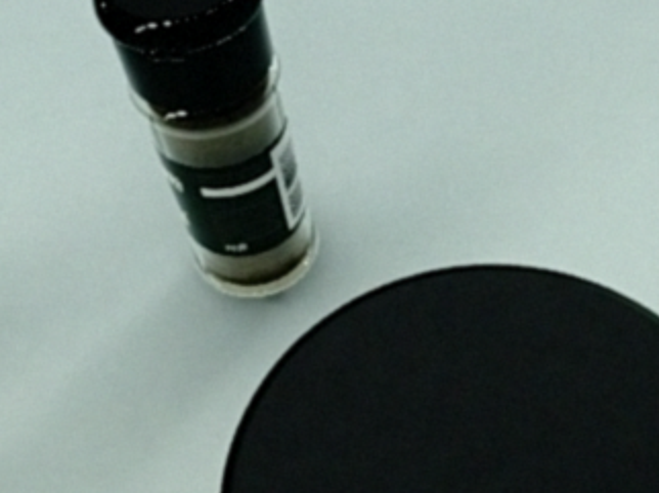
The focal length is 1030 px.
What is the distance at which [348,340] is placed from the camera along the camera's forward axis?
17.4cm

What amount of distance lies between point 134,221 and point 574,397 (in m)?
0.224

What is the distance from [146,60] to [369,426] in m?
0.127

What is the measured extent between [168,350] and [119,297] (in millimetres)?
28

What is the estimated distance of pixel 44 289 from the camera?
0.345 meters

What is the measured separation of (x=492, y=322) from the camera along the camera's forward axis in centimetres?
17.3

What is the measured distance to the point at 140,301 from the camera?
0.338m

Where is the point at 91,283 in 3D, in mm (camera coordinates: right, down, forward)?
(-75, 13, 345)

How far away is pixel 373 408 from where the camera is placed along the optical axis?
0.544ft

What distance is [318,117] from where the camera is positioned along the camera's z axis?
37.9 centimetres

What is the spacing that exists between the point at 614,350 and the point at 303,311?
17.0 cm

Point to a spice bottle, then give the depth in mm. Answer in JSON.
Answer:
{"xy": [222, 193], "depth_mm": 292}

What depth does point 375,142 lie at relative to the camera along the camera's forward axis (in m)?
0.368

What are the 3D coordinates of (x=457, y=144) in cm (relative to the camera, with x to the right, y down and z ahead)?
(4.5, -3.6, 36.3)

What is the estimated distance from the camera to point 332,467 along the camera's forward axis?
16.0 cm
